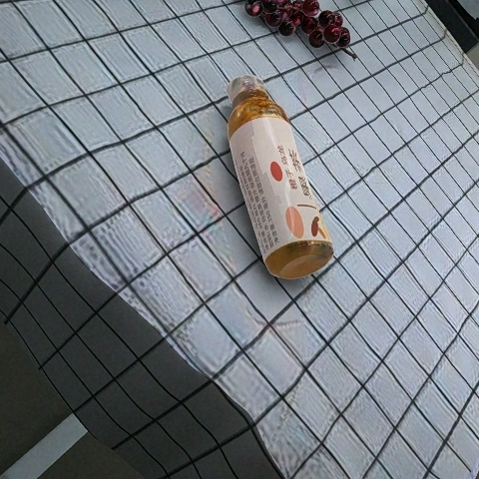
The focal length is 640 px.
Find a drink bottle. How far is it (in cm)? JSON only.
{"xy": [294, 239], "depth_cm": 51.1}
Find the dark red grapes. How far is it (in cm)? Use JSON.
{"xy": [288, 19], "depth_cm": 71.0}
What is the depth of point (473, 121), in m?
0.919
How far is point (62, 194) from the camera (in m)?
0.466
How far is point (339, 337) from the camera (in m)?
0.569
